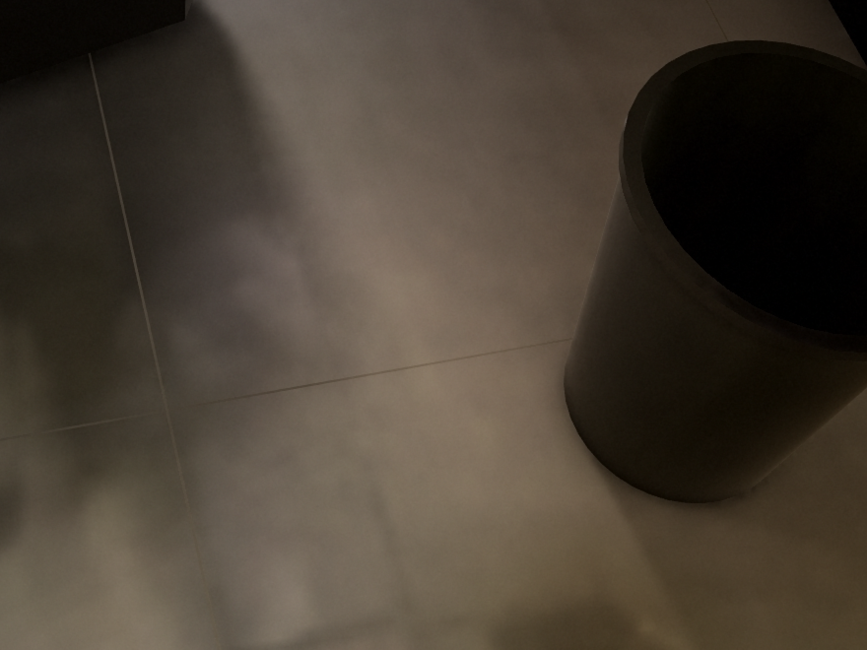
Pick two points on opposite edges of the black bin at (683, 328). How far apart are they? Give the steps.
Physical size ≈ 33.3 cm
Opposite edges: (731, 497), (838, 57)
Size in pixels = √((838 − 731)² + (497 − 57)²) = 453 px
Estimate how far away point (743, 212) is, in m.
1.056
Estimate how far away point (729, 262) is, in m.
1.100
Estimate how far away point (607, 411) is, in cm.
98.9
